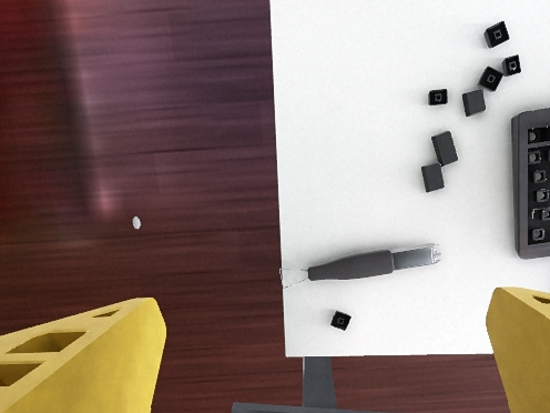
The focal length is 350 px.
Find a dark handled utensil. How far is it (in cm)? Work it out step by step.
Pixel: (352, 267)
Opposite edges: (308, 274), (436, 252)
Size in the image = sqrt((436 - 308)^2 + (274 - 252)^2) = 130 px
Physical size ≈ 13.1 cm
Depth = focal length * physical size / size in the image = 350 * 13.1 / 130 = 35.3 cm
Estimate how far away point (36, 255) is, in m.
1.118
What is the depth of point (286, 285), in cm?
37.5
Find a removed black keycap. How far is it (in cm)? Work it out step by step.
Pixel: (448, 155)
Opposite edges: (440, 133), (449, 164)
Size in the image = sqrt((449 - 440)^2 + (164 - 133)^2) = 32 px
Physical size ≈ 3.1 cm
Depth = focal length * physical size / size in the image = 350 * 3.1 / 32 = 33.9 cm
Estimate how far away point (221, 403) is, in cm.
121.7
